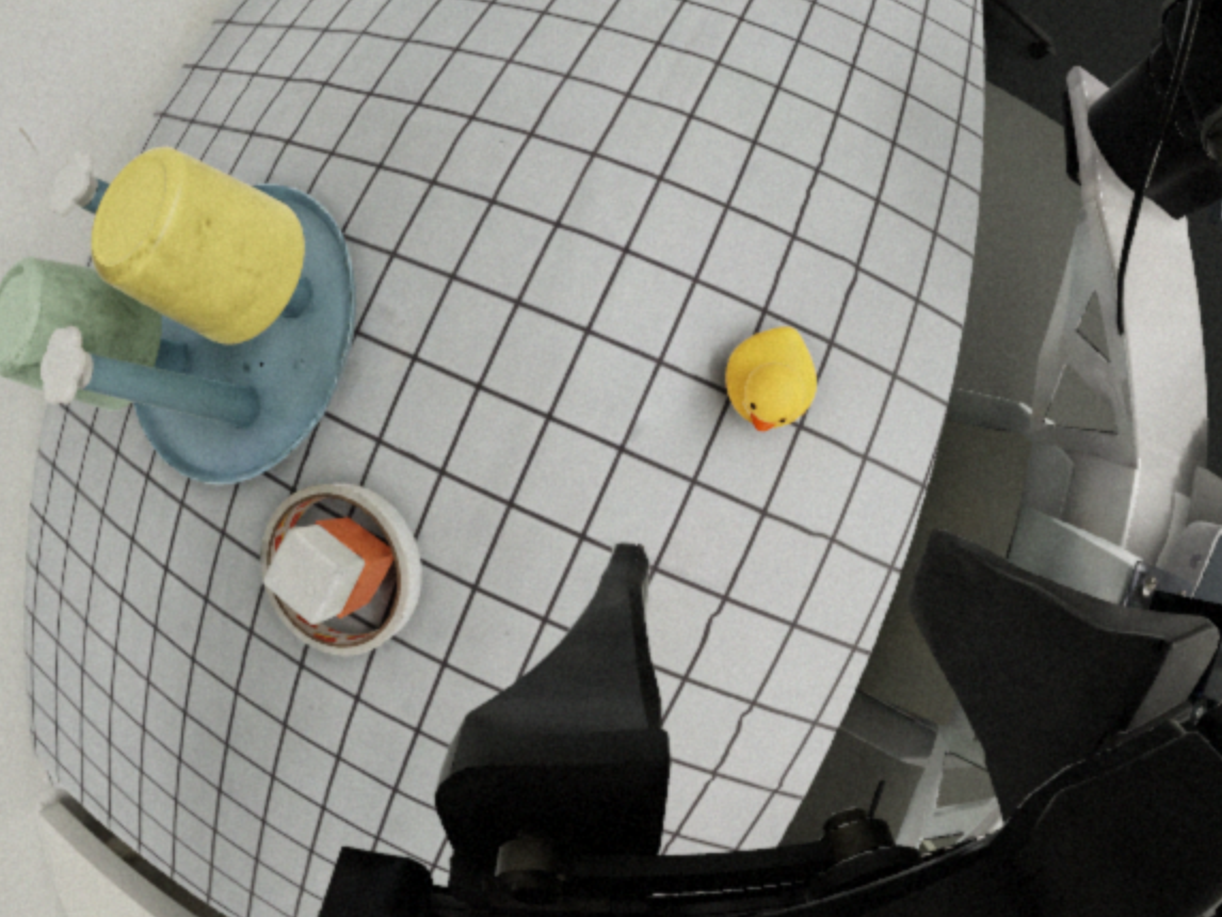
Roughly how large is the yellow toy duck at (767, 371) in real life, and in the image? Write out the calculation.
True size ≈ 4.6 cm
Opposite edges: (753, 335), (788, 424)
Apparent size = sqrt((788 - 753)^2 + (424 - 335)^2) = 96 px
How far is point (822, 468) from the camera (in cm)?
27.1
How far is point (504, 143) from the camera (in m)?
0.281
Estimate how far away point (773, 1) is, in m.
0.284
